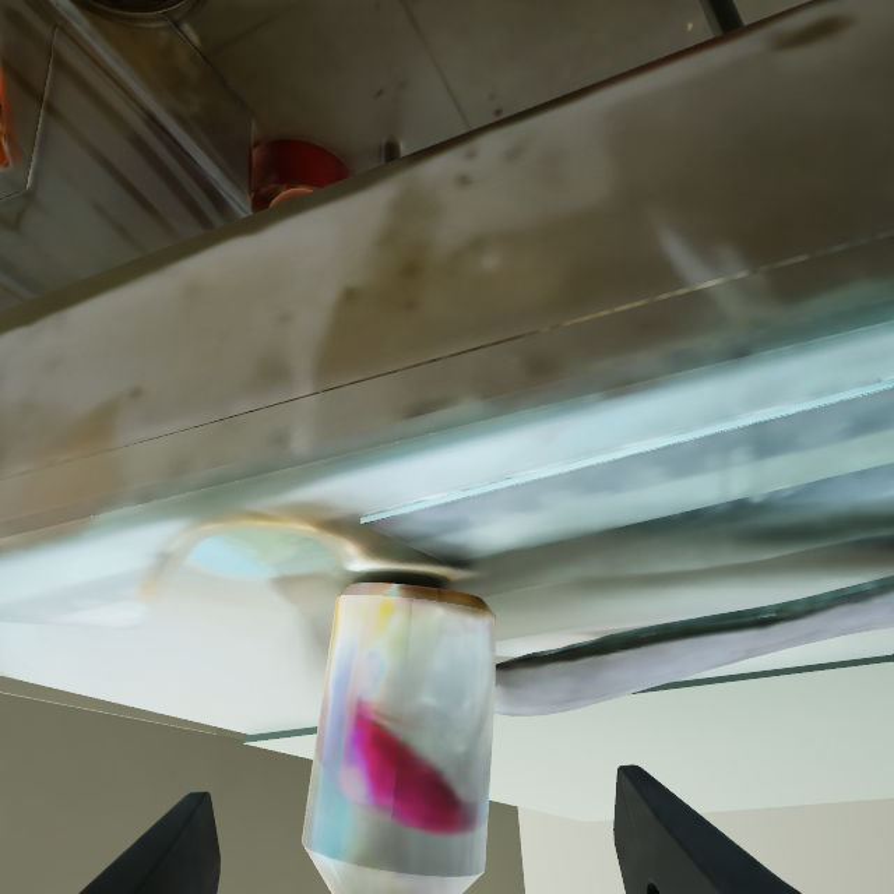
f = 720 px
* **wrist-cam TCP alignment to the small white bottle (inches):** 0.0 to the right, 0.9 up
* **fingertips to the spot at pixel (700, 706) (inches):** 5.4
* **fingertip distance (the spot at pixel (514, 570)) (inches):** 1.5
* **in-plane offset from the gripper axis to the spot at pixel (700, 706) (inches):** 3.4 to the right, 2.3 down
